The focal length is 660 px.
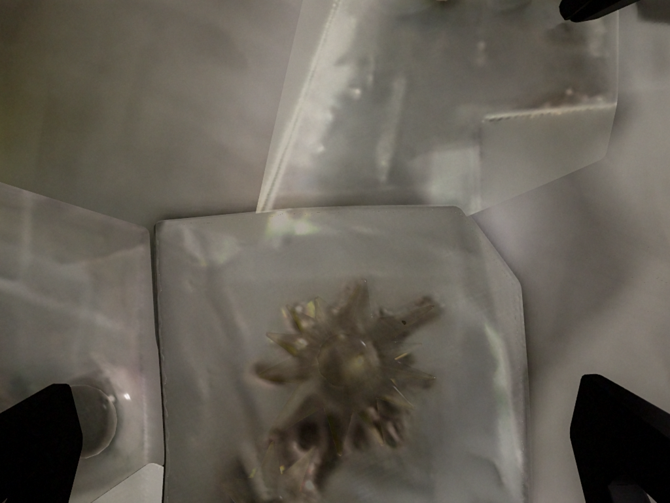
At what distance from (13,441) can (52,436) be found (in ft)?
0.043

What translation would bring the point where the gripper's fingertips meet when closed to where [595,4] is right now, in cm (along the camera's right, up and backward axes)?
(5.3, 7.6, -1.2)

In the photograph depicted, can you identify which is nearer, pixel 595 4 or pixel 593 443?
pixel 593 443

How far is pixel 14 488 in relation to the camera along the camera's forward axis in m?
0.096

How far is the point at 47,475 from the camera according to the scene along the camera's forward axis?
0.107 metres

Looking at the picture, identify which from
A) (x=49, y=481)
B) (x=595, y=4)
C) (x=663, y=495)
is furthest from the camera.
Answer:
(x=595, y=4)

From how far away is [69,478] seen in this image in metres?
0.115

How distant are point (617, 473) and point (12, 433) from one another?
9.1 cm

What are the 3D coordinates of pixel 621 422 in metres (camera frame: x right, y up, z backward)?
(0.042, -0.025, -0.097)

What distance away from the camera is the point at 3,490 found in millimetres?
93

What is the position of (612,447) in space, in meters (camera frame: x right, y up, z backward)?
(0.042, -0.030, -0.101)

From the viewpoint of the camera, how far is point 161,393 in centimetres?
13.4

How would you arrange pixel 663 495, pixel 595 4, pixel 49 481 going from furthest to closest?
pixel 595 4
pixel 49 481
pixel 663 495

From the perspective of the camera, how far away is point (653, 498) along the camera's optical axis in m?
0.089

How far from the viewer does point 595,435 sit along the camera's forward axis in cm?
10.7

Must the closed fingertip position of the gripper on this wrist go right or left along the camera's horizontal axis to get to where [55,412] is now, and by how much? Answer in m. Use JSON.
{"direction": "left", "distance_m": 0.044}

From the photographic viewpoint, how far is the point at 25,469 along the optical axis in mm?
99

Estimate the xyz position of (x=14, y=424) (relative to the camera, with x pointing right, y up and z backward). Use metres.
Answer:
(-0.046, -0.025, -0.096)

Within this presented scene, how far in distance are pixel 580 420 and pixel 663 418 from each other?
0.023 meters

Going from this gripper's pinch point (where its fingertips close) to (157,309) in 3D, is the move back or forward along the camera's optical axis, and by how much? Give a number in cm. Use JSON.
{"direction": "forward", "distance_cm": 1.9}

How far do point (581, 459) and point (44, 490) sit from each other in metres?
0.089

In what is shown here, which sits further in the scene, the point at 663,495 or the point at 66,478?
the point at 66,478

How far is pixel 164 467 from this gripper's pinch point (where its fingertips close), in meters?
0.038

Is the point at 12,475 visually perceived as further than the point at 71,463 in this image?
No

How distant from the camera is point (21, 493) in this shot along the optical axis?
10.6 cm
